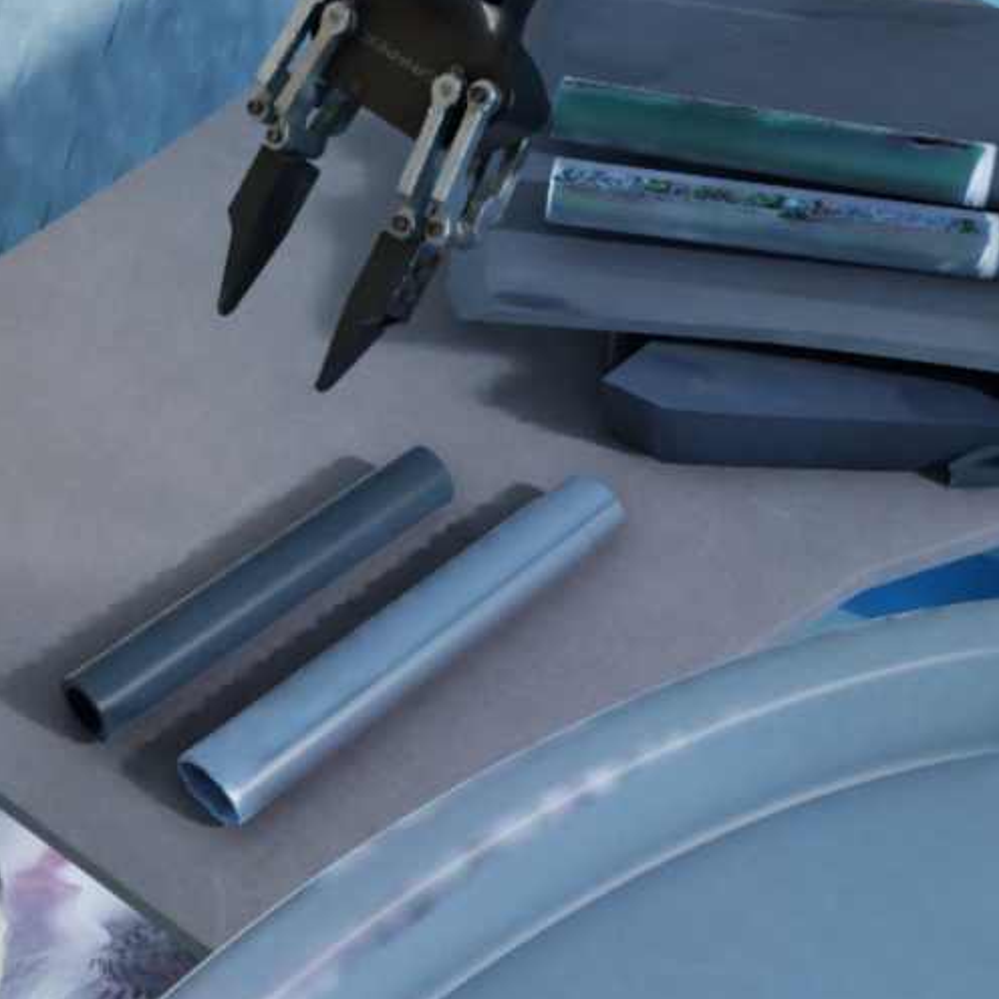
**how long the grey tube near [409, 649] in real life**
0.201 m

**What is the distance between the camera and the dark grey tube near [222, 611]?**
0.815 m

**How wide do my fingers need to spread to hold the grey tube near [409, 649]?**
0.031 m

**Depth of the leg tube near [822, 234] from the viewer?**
0.895 m

